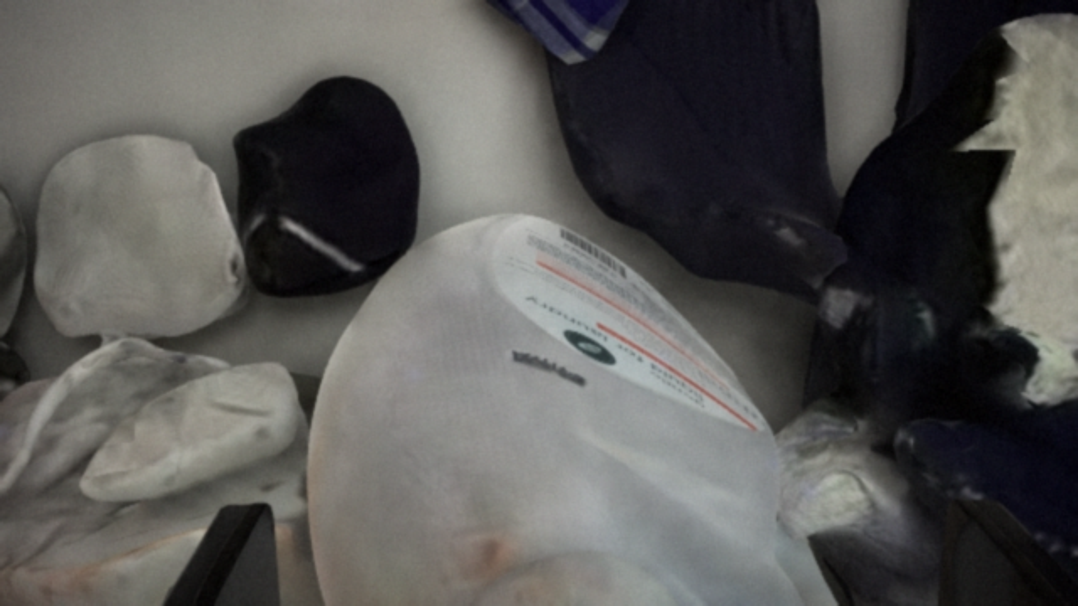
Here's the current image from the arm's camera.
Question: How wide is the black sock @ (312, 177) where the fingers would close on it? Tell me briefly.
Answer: Approximately 6.9 centimeters.

